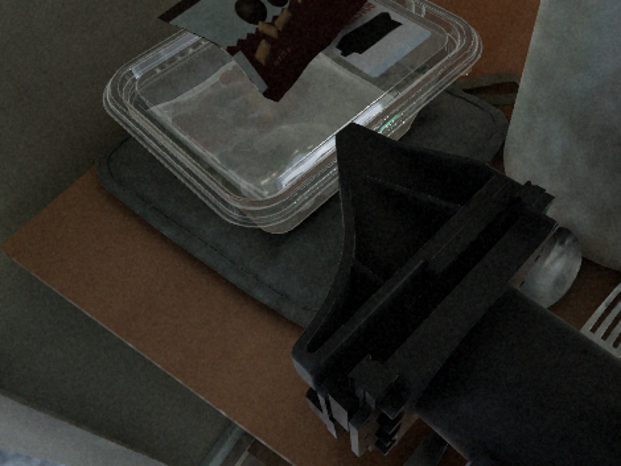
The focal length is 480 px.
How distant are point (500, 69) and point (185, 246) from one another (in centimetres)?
27.1

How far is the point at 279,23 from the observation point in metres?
0.256

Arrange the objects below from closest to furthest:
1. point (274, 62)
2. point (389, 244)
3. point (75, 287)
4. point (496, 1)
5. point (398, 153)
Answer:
point (389, 244), point (398, 153), point (274, 62), point (75, 287), point (496, 1)

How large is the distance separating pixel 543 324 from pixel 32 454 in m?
0.492

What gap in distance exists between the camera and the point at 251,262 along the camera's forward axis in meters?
0.279

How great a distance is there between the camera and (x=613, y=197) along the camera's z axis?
0.229m

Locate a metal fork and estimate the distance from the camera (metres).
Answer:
(609,317), 0.253 metres

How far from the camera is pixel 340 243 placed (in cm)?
27.9

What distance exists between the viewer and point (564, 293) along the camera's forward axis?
257 mm

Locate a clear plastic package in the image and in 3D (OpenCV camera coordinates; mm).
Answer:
(286, 207), at (-11, -12, 222)

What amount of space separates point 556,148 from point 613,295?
0.087 meters

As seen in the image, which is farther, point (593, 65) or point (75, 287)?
point (75, 287)

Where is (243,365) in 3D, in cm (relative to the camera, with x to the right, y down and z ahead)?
(-3.6, 7.1, 25.6)

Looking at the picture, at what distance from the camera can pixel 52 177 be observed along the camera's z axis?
1.154ft

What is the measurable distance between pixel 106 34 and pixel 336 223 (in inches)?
8.23

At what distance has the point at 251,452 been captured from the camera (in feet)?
3.157

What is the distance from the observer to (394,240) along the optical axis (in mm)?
179

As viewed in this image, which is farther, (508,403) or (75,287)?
(75,287)

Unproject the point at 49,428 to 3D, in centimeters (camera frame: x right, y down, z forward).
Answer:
(-24.8, 18.6, 45.9)
